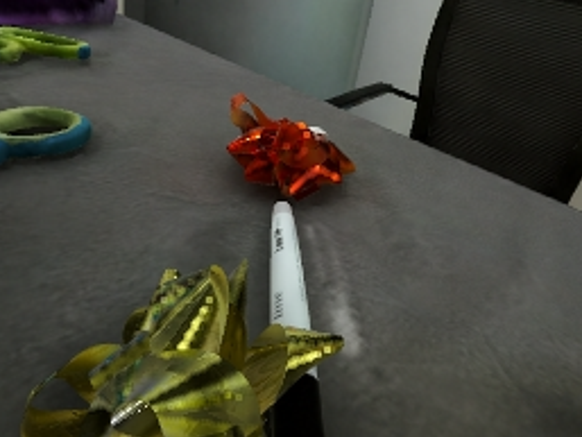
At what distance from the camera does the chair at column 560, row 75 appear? About 79.7 centimetres.
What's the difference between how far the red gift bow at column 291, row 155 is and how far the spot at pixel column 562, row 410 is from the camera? My estimate is 6.7 centimetres.
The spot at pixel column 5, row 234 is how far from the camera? 16.3 centimetres.
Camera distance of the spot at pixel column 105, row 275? I'd estimate 15.1 centimetres.
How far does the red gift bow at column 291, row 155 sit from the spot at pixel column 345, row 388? That's roughly 10.4 centimetres.
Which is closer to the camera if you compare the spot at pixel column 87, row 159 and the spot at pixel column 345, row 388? The spot at pixel column 345, row 388, it seems.
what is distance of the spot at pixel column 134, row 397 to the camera That's 5.1 centimetres.
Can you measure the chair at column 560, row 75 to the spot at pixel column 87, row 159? That's roughly 91.2 centimetres.
